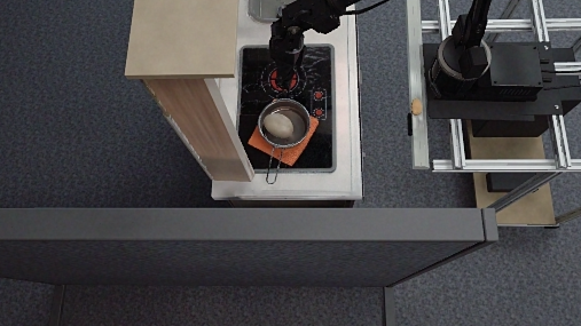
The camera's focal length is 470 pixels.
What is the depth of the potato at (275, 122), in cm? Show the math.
Real size ≈ 5.6 cm
Edges: (267, 116), (290, 134)
Size in pixels = √((290 - 267)² + (134 - 116)²) = 29 px
Distance from the camera = focal length × real size / size in pixels = 470 × 5.6 / 29 = 90.8 cm
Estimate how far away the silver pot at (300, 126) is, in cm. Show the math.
Real size ≈ 7.8 cm
Edges: (257, 125), (291, 148)
Size in pixels = √((291 - 257)² + (148 - 125)²) = 41 px
Distance from the camera = focal length × real size / size in pixels = 470 × 7.8 / 41 = 89.4 cm
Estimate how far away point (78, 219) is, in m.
0.623
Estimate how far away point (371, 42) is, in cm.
170.7
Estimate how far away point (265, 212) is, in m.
0.615
